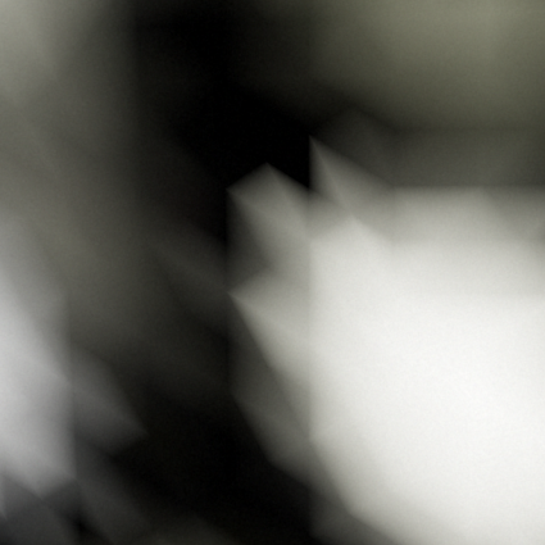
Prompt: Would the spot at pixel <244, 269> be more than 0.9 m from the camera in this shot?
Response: Yes

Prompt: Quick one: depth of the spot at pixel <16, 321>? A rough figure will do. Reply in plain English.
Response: Maybe 1.3 m.

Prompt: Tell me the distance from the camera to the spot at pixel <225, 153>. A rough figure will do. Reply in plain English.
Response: Maybe 1.2 m.

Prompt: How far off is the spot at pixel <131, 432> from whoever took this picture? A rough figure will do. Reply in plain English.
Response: About 1.3 m.

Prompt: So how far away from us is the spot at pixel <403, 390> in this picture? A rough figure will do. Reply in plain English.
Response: It's roughly 1.3 m from the lens.

